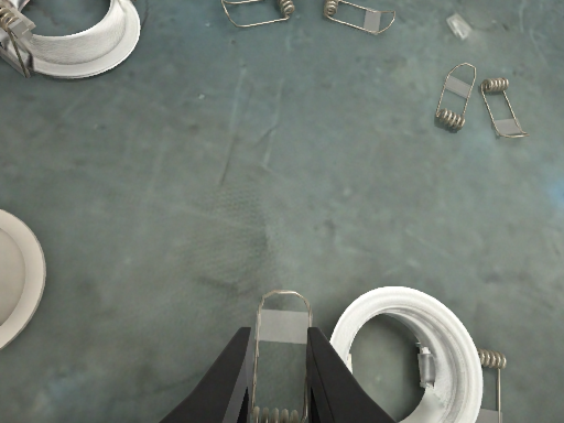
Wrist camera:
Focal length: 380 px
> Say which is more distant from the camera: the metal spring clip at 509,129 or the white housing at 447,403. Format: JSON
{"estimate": "metal spring clip"}
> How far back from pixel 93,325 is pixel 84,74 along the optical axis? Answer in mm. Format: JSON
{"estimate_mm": 26}
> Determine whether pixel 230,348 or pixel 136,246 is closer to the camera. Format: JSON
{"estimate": "pixel 230,348"}
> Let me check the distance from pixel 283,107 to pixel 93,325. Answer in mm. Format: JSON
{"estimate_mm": 129}
